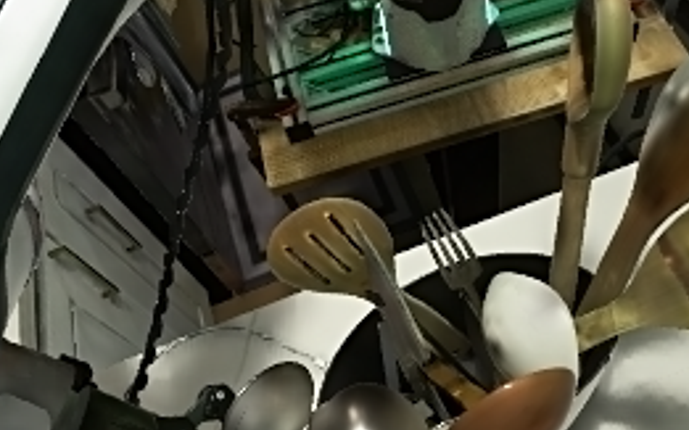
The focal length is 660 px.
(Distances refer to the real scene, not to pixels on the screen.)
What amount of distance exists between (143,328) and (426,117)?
0.564m

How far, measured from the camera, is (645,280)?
1.215 ft

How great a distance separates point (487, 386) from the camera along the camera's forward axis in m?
0.553

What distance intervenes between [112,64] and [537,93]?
656 millimetres

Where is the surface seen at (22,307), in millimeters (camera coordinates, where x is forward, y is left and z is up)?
(704, 349, -98)

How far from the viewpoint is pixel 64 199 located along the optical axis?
982 millimetres

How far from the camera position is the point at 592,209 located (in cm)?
61.8

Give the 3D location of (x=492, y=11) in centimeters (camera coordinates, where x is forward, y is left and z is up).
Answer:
(95.3, -21.2, 29.7)

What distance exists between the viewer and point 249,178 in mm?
1859

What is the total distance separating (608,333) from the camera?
1.343 feet

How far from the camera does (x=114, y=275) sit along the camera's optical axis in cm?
105.1

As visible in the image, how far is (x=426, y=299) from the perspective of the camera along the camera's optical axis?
47.6 cm
